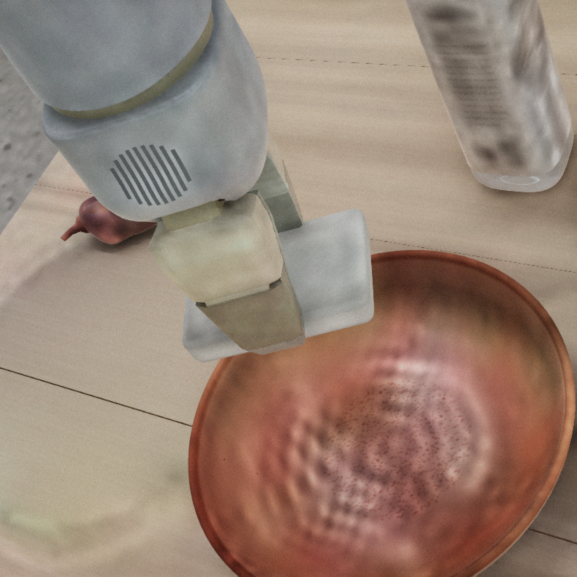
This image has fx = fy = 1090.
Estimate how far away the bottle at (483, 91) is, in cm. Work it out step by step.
Physical size ≈ 6.8 cm
Opposite edges: (444, 106), (555, 64)
Size in the image = sqrt((555 - 444)^2 + (106 - 64)^2) = 119 px
Depth = focal length * physical size / size in the image = 1090 * 6.8 / 119 = 62.3 cm
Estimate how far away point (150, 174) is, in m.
0.424
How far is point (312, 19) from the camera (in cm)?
86.9
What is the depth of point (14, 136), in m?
1.749
